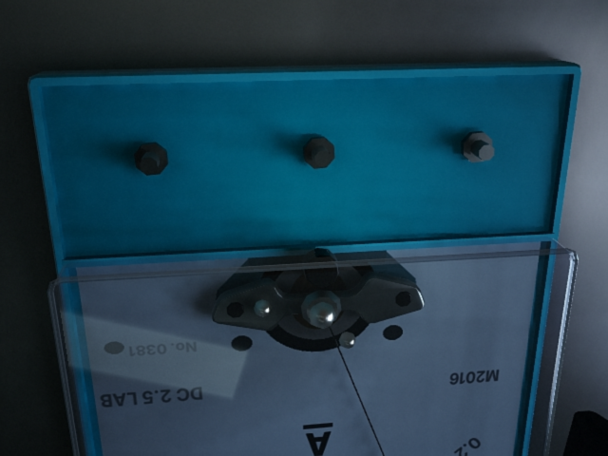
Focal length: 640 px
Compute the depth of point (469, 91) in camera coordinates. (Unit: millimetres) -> about 113 millimetres
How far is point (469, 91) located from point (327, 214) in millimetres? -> about 33 millimetres
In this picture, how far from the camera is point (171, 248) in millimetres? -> about 116 millimetres
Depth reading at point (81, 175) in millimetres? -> about 109 millimetres
